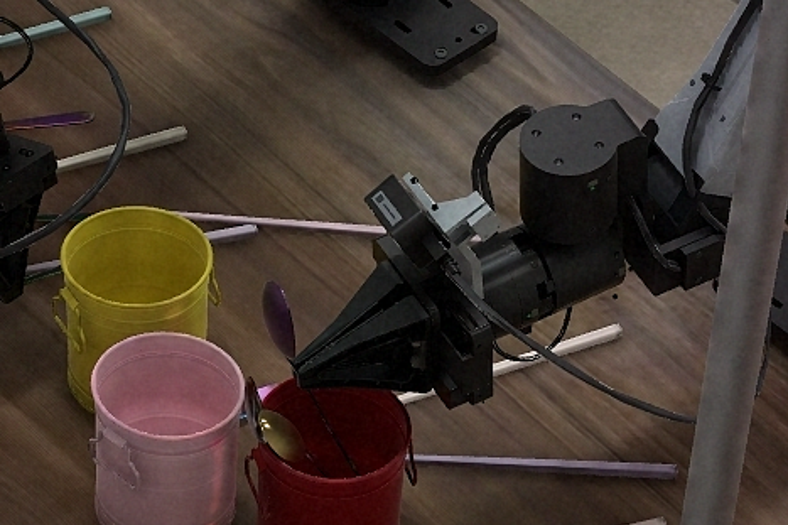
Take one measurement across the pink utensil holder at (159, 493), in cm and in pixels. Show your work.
Physical span: about 8.9 cm
Edges: (89, 440), (237, 447)
Apparent span = sqrt((237 - 89)^2 + (447 - 440)^2) = 148 px
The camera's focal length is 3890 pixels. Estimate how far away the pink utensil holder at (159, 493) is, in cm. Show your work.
Depth = focal length * physical span / apparent span = 3890 * 8.9 / 148 = 233.9 cm
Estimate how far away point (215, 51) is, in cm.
268.3
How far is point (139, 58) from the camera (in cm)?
267.3
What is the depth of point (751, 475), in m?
2.45
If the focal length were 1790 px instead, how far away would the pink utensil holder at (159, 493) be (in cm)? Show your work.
Depth = focal length * physical span / apparent span = 1790 * 8.9 / 148 = 107.6 cm
